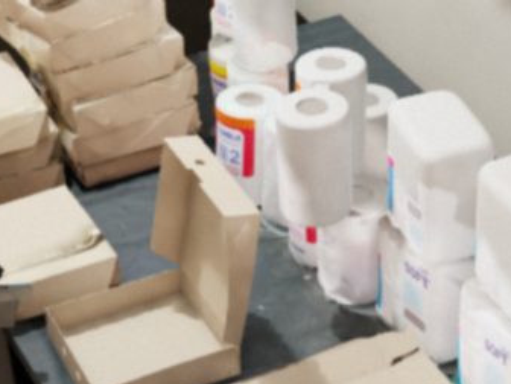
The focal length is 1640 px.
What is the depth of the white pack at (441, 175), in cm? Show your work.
Actual size ≈ 25.2 cm
Edge pixels: (441, 91), (441, 261)
Size in pixels = 261 - 91 = 170 px
Depth = focal length * actual size / size in pixels = 1640 * 25.2 / 170 = 243.1 cm
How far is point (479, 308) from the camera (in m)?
2.348
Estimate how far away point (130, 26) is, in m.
2.938
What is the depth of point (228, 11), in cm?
299.4
